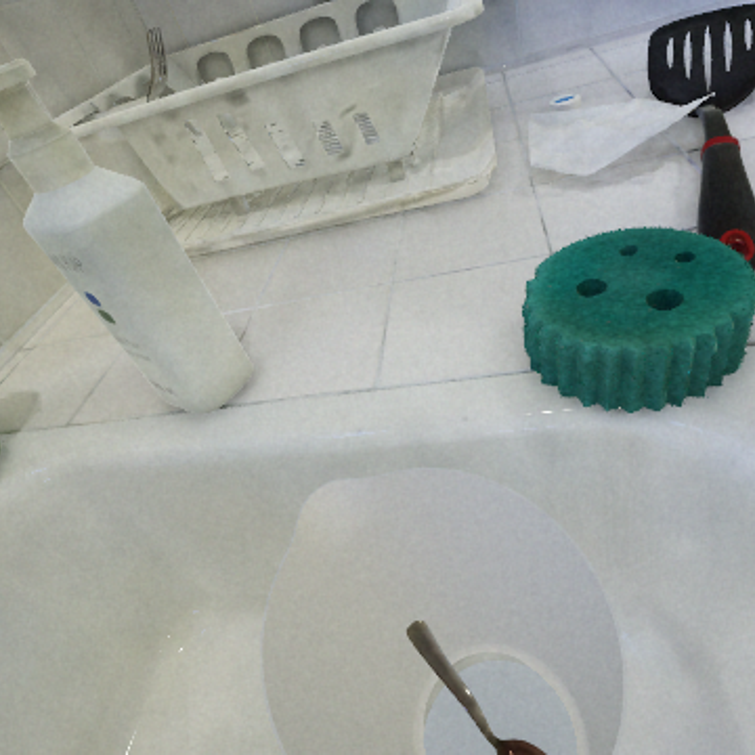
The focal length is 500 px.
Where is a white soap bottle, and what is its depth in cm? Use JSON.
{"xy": [128, 231], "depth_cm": 24.6}
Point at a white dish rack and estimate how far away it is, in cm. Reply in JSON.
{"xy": [355, 108], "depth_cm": 43.1}
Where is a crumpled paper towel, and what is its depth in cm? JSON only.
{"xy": [607, 139], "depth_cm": 40.7}
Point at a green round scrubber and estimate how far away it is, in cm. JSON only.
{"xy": [630, 303], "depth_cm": 22.8}
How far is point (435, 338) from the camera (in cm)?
30.8
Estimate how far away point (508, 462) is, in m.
0.26
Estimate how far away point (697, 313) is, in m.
0.21
